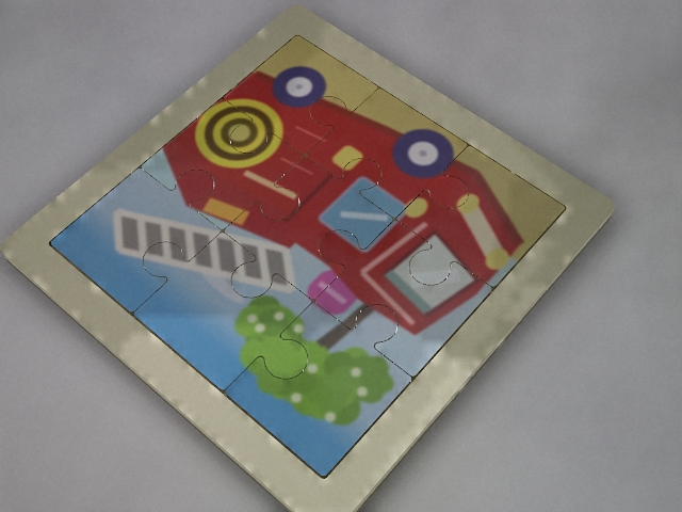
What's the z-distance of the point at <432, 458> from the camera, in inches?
About 8.1 inches

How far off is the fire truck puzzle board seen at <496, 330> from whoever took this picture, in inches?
About 8.5 inches

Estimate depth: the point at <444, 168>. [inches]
About 9.4 inches

